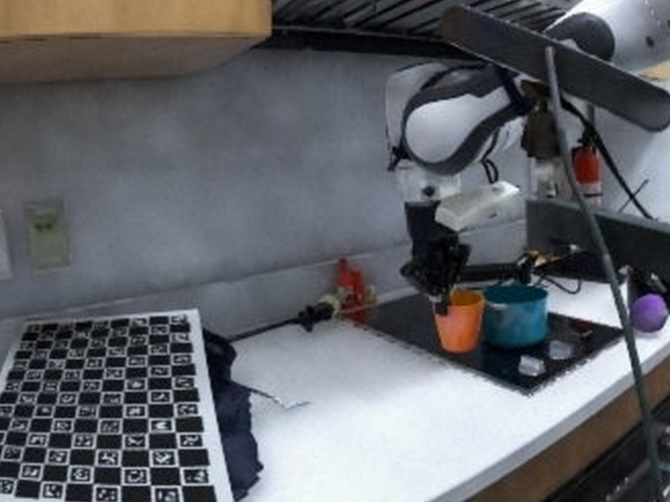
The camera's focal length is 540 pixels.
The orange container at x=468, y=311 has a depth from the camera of 76.5 centimetres.
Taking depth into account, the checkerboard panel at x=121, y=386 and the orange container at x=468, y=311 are 49.0 centimetres apart.
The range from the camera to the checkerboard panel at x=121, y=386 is 63.7 centimetres.
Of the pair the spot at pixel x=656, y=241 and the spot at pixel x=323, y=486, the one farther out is the spot at pixel x=323, y=486.
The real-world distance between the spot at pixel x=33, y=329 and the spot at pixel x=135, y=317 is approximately 18.7 centimetres.
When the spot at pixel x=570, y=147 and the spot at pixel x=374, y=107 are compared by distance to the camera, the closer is the spot at pixel x=374, y=107.
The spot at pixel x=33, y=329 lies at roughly 78.6 centimetres from the camera.
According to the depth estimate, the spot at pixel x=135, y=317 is 79.8 centimetres from the camera.
